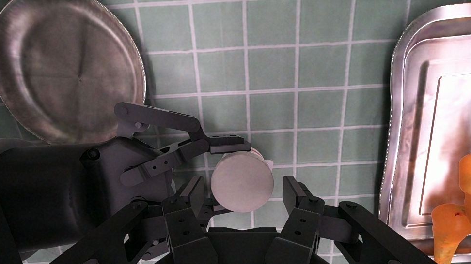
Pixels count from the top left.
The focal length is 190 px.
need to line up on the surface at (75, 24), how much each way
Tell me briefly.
15.1 cm left and 13.4 cm up in the tool frame.
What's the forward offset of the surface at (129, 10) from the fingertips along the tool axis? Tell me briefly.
Looks like 5.4 cm.
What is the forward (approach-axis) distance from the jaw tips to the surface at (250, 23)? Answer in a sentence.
The surface at (250, 23) is 5.4 cm ahead.
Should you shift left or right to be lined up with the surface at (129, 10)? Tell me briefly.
Left.
